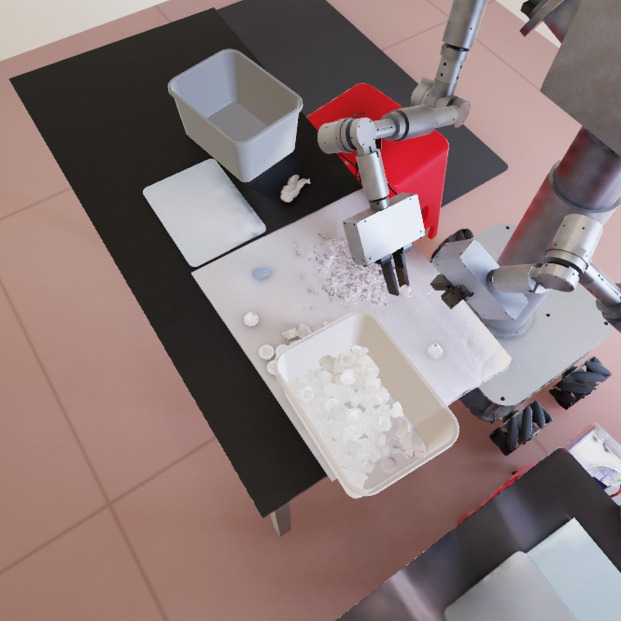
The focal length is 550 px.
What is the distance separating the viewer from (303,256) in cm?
119.3

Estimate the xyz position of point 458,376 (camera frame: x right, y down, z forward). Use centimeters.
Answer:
(28.8, 12.8, 106.3)

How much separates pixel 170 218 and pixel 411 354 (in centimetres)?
61.1

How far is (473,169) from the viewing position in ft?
7.517

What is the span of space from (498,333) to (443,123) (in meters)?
0.694

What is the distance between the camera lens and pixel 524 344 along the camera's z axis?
159.2 centimetres

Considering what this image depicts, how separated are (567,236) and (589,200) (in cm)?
42.9

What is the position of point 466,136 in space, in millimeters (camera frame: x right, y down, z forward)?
(675, -752, 2380)

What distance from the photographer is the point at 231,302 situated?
1.135 m

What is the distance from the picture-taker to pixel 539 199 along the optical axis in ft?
3.954

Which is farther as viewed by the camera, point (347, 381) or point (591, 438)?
point (591, 438)

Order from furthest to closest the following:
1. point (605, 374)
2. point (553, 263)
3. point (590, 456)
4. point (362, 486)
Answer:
point (605, 374), point (590, 456), point (362, 486), point (553, 263)

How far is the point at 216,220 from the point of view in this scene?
1.237 metres

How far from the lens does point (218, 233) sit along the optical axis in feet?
4.004

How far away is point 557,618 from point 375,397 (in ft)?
1.471

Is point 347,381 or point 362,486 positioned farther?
point 347,381

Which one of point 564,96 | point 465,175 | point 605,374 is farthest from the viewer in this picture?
point 465,175

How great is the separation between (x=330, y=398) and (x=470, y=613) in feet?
1.344

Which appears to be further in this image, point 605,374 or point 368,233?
point 605,374

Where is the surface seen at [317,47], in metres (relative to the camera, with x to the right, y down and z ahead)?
(0.031, -1.263, 2.642)

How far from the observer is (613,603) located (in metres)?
0.886

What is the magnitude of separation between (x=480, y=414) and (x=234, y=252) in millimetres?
909

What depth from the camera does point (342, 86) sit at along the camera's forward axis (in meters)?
2.515
